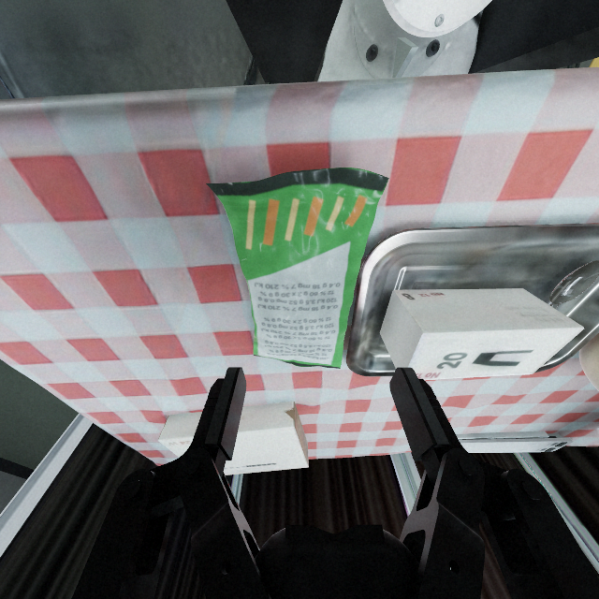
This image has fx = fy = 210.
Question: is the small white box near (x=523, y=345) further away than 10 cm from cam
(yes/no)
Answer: yes

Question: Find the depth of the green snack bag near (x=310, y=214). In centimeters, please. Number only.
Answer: 12.1

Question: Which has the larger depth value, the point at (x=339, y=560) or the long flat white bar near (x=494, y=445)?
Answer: long flat white bar near (x=494, y=445)

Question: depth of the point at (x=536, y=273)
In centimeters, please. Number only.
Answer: 18.8

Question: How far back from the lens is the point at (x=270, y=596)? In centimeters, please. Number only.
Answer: 5.7

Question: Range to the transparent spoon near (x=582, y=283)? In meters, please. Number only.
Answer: 0.191

